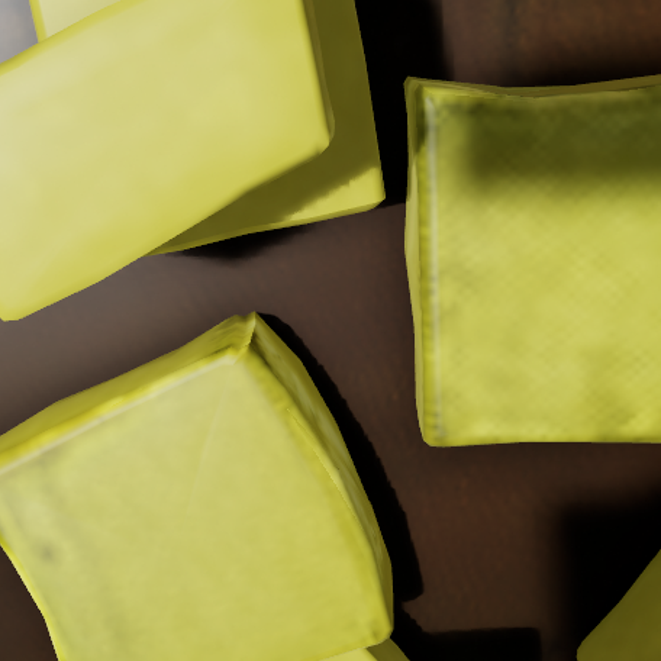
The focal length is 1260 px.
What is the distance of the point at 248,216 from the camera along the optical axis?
0.15m

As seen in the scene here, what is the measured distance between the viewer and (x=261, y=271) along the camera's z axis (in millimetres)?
167

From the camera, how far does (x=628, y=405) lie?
154mm

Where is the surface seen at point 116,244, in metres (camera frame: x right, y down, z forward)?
(-0.019, -0.008, 0.113)

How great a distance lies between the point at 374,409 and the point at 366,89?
0.05m

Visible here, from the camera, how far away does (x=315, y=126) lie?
0.11m

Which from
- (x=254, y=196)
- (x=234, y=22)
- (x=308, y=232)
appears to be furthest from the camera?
(x=308, y=232)

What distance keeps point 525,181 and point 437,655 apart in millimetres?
72

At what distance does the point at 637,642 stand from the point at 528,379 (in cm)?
4.3

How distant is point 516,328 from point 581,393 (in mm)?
12

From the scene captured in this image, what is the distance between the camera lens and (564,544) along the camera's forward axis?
177 millimetres

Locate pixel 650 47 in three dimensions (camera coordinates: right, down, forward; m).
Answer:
(0.040, -0.036, 0.162)

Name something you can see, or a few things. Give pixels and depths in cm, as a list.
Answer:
- yellow block [32, 186]: 11.1 cm

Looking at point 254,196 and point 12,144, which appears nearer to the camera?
point 12,144

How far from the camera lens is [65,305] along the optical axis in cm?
16.8

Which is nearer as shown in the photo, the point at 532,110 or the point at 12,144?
the point at 12,144

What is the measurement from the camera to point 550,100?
0.480 feet

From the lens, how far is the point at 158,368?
0.16m
